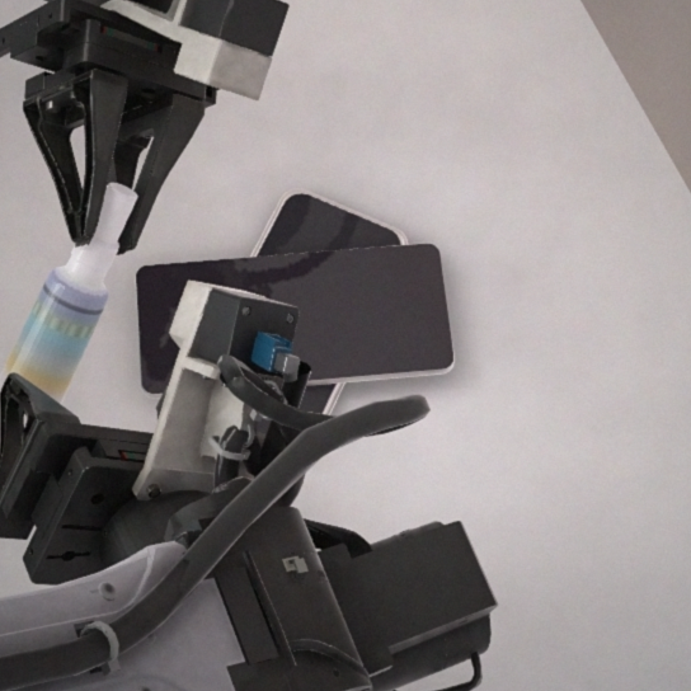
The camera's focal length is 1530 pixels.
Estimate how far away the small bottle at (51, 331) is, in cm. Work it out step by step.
Physical span ≈ 3.1 cm
Edges: (26, 320), (86, 347)
Apparent span = sqrt((86 - 26)^2 + (347 - 320)^2) = 66 px
Distance from the camera = focal length * physical span / apparent span = 1530 * 3.1 / 66 = 71.9 cm
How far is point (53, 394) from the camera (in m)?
0.736
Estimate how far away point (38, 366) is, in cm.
72.7
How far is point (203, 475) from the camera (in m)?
0.632
